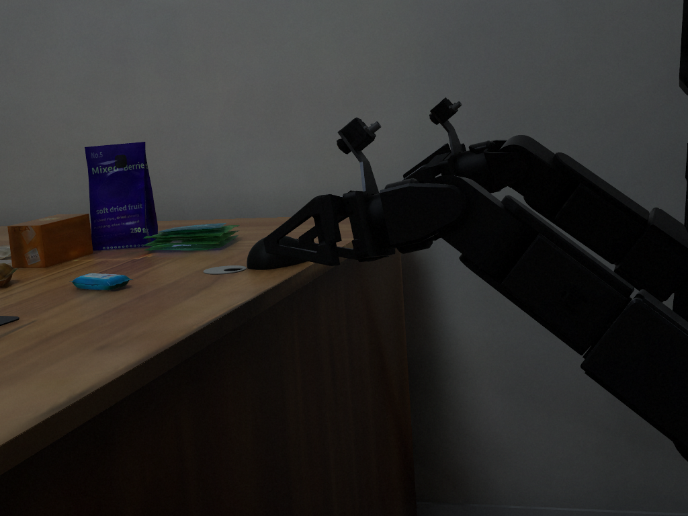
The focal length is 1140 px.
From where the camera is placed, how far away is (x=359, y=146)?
3.713 ft

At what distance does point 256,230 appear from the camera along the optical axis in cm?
227.7

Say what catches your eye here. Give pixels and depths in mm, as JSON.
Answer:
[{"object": "light blue packet", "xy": [108, 283], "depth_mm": 1692}, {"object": "orange box", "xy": [66, 246], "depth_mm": 2028}]

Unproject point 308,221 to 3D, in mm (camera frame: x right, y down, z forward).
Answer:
(-73, -76, 2358)

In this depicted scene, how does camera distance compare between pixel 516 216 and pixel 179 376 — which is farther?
pixel 179 376

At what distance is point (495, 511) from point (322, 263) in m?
1.518

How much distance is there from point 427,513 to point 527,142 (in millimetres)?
1209

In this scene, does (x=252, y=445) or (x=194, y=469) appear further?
(x=252, y=445)

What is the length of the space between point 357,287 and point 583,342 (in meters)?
1.039

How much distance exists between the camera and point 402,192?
3.573 feet

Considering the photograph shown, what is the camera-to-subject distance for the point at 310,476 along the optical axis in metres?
1.793

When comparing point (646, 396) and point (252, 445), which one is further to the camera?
point (252, 445)

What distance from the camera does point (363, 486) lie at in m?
2.080

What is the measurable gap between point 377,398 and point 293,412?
493 mm

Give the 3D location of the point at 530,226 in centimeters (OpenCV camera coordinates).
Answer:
(17.8, -3.0, 108.9)

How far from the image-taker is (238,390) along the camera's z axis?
151.2cm

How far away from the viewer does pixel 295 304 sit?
1742 millimetres

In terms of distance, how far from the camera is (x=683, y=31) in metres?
0.994
